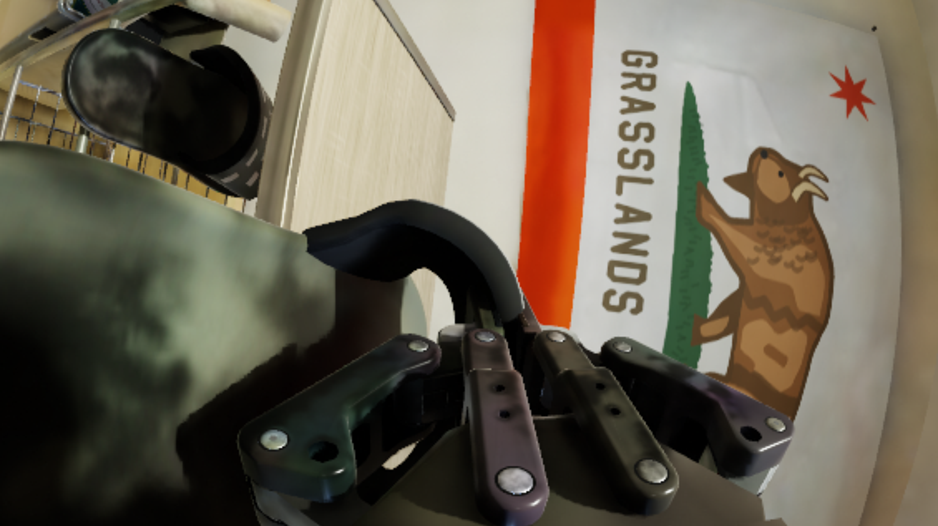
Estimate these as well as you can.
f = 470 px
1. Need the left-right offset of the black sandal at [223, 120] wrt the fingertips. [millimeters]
Left 219 mm.
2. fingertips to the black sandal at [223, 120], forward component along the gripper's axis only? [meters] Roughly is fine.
0.30 m.
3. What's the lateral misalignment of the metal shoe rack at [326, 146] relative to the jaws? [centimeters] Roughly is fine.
Left 8 cm.
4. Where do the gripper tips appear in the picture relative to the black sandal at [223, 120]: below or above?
Below.
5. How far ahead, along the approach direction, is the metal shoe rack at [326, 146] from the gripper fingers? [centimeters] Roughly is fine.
10 cm.
